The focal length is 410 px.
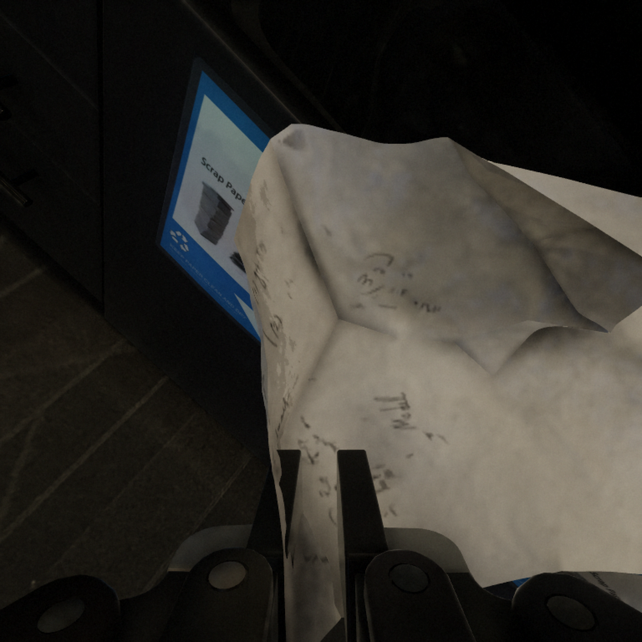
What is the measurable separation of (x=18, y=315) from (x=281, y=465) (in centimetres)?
82.8

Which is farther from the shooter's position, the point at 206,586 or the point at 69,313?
the point at 69,313

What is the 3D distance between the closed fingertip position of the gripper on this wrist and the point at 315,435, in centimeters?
3.2

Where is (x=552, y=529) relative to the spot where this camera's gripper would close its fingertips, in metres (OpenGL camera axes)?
(0.060, -0.013, -0.005)

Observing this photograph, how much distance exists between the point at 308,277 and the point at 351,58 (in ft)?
1.352

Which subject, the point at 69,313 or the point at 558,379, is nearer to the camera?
the point at 558,379

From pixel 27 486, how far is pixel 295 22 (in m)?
0.751

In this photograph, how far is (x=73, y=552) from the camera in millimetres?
654

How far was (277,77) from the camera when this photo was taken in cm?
23.1

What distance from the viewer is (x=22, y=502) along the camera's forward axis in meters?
0.646

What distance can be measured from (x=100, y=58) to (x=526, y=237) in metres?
0.328

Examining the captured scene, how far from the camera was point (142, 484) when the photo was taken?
2.386ft

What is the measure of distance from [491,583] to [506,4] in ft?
1.930

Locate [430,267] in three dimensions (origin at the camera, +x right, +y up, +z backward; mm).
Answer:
(34, 16, -126)

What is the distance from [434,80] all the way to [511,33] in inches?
3.80

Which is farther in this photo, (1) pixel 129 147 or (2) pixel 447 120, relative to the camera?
(2) pixel 447 120

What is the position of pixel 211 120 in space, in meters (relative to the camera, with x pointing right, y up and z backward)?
(-0.070, 0.128, -0.262)

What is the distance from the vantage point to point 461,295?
0.127 metres

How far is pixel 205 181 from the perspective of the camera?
1.011ft

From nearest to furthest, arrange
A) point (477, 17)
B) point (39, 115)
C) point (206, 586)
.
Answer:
point (206, 586) → point (39, 115) → point (477, 17)

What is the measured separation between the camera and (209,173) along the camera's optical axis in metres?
0.299

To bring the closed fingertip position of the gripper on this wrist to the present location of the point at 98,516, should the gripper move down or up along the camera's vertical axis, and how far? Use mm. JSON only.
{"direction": "down", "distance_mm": 285}

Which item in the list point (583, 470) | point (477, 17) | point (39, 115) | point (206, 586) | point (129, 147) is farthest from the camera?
point (477, 17)

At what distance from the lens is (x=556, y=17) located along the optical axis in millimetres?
599

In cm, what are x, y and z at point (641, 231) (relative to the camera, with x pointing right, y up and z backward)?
(5.9, 1.6, -7.5)

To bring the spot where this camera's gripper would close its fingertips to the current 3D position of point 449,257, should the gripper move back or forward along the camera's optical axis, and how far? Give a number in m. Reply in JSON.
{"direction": "forward", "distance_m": 0.020}

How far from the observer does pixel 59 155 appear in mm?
426
